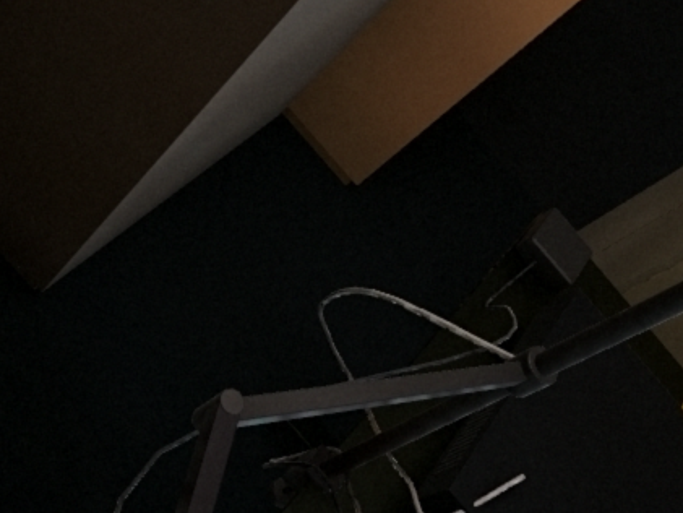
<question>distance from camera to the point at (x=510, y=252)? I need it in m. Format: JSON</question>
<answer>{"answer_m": 1.73}</answer>
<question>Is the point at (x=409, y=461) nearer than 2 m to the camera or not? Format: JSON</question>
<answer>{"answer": true}</answer>
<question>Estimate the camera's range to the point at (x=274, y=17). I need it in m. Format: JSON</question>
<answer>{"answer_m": 1.43}</answer>
